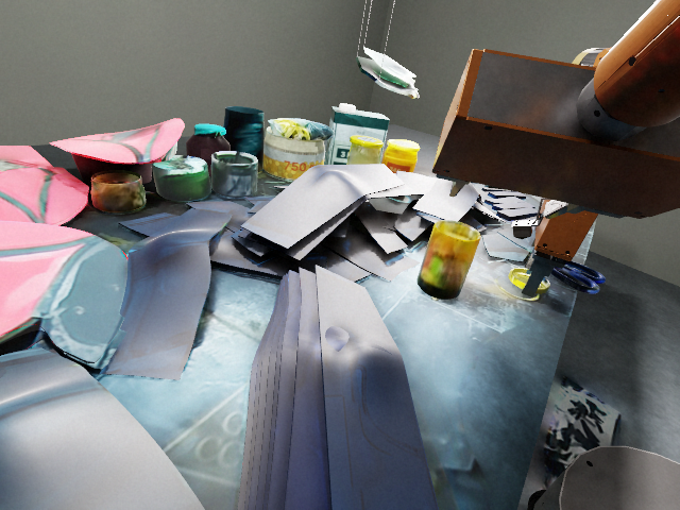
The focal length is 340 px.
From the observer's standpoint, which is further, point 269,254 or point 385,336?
point 269,254

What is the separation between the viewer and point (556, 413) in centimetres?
124.1

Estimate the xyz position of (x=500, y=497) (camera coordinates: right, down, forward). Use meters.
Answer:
(0.119, 0.179, 0.250)

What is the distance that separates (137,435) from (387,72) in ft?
2.261

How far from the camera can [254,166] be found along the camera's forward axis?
635mm

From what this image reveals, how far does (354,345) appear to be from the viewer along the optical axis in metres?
0.282

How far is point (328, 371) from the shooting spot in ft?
0.840

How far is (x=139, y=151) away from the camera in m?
0.512

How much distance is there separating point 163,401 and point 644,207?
382 mm

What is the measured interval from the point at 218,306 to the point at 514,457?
316mm

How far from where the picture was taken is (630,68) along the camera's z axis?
139mm

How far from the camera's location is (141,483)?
0.160 meters

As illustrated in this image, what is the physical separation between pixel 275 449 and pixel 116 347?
0.184 metres

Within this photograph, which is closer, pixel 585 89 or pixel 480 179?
pixel 585 89

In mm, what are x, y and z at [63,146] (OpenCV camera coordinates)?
(-438, -172, 536)

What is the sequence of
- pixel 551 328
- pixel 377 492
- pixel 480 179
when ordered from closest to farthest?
pixel 377 492 < pixel 480 179 < pixel 551 328

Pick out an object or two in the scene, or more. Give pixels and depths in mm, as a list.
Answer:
- open yellow jar (446,239): 418 mm

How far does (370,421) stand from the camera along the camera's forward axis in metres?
0.246
